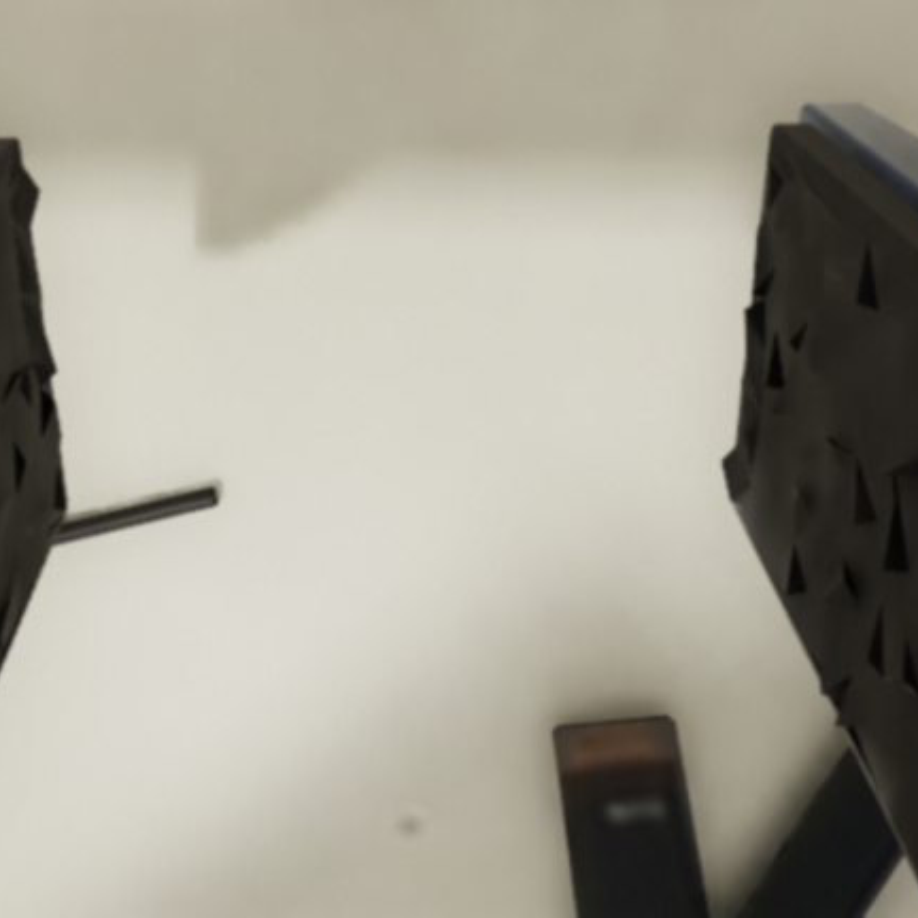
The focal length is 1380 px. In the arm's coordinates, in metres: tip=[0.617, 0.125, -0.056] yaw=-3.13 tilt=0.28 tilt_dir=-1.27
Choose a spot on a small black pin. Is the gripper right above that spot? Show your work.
Small black pin: at (168, 511)
Where the gripper would land: (424, 280)
Offset right in the picture ≈ -0.024 m
Offset up in the picture ≈ -0.022 m
Picture right, in the arm's axes = (cos(yaw), sin(yaw)) = (cos(-3.13), sin(-3.13)) = (-1.000, -0.012)
Picture up, in the arm's axes = (-sin(yaw), cos(yaw)) = (0.012, -1.000)
Move = offset right × picture right + offset up × picture up = -0.024 × (-1.000, -0.012) + (-0.022) × (0.012, -1.000) = (0.024, 0.022) m
Target = tip + move = (0.617, 0.125) + (0.024, 0.022) = (0.641, 0.147) m
Length of the move = √(0.024² + 0.022²) = 0.033 m
Lined up (within 0.02 m)? 0.033 ≥ 0.02, so no
